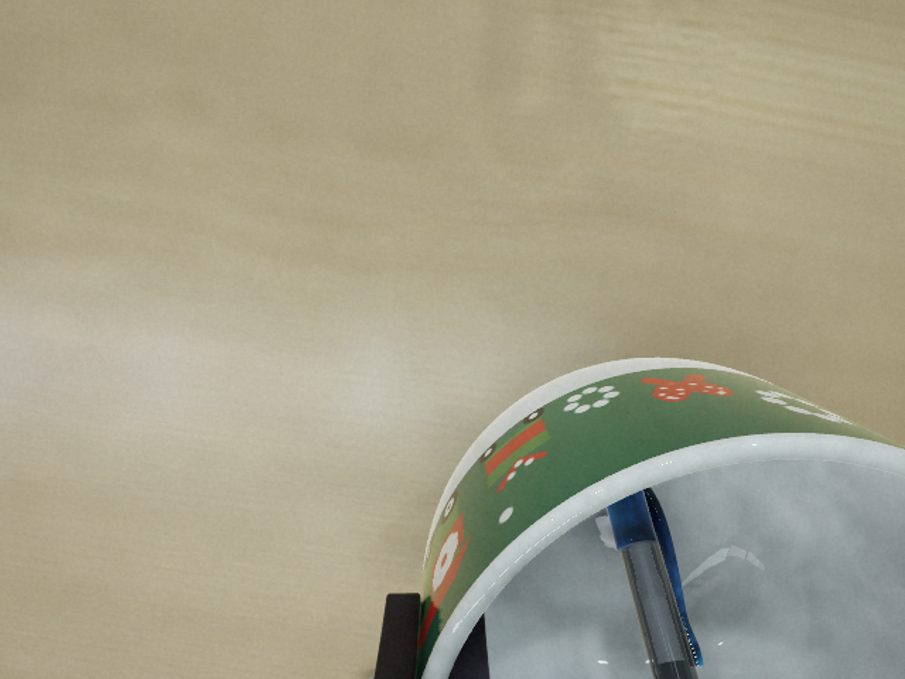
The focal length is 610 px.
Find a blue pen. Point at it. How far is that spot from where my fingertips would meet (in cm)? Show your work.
Where the fingertips would meet: pixel (435, 635), depth ≈ 13.2 cm
Blue pen: pixel (655, 613), depth ≈ 14.7 cm
Forward = object depth - fingertip depth = 14.7 - 13.2 = 1.5 cm
Right of the fingertips ≈ 5.2 cm
Down from the fingertips ≈ 0.2 cm
Total distance = √(forward² + right² + down²) = √(1.5² + 5.2² + 0.2²) = 5.4 cm
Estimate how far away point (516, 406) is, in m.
0.150
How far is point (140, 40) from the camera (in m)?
0.186
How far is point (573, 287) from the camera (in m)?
0.202
